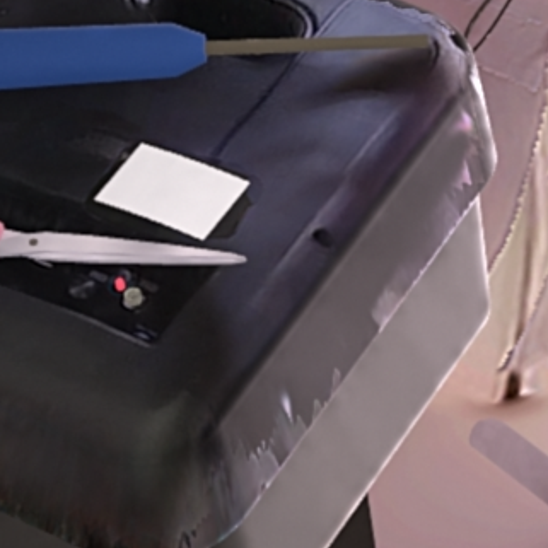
The spot at pixel (50, 161) is at a depth of 1.8 metres.
The scene depth at the blue handled screwdriver at (17, 64) is 1.8 metres.
The spot at pixel (222, 219) sits 1.7 metres from the camera.
The scene depth at the spot at pixel (434, 323) is 1.9 metres.
Seen from the camera, the spot at pixel (164, 316) lies at a depth of 1.7 metres.
